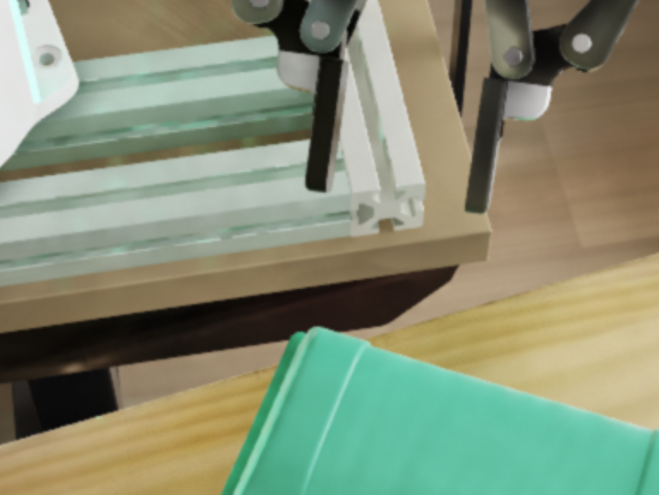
1. The point at (229, 468) to the point at (81, 128), how far?
1: 18.4 centimetres 2: 9.4 centimetres 3: 35.8 centimetres
3: 35.8 centimetres
2. How far does the camera sit from the point at (380, 437)?
1: 85.0 centimetres 2: 45.0 centimetres 3: 12.6 centimetres 4: 23.8 centimetres
2: 45.0 centimetres
3. Can you tell how far the point at (131, 114) is from the camera?
1: 87.3 centimetres 2: 49.7 centimetres
1: 87.3 centimetres
4. what's the real distance the point at (380, 437) to the point at (584, 205)
1: 78.4 centimetres 2: 44.5 centimetres 3: 138.0 centimetres
3: 138.0 centimetres
5. Is the point at (229, 468) nearer to the camera than the point at (452, 215), or the other way round?
1: the point at (229, 468) 2: the point at (452, 215)
1: the point at (229, 468)
6. Looking at this photo, what's the depth of the point at (584, 205)?
1: 68.7 centimetres 2: 42.4 centimetres 3: 180.2 centimetres 4: 111.2 centimetres
3: 180.2 centimetres
7. Does the point at (507, 128) sit beyond the 400 centimetres mark from the camera?
1: No 2: Yes
1: No
